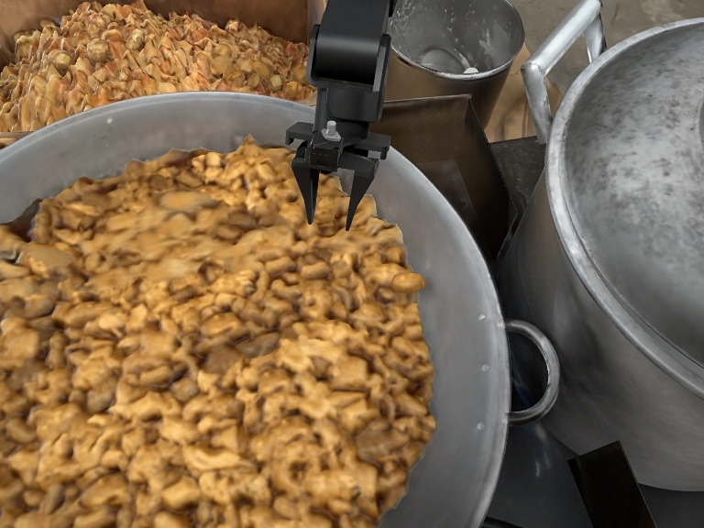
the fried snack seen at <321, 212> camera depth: 639 mm
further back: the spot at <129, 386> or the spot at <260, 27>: the spot at <260, 27>
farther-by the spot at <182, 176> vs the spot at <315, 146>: 195 mm
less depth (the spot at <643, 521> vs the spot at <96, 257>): the spot at <643, 521>
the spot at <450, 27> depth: 1293 mm
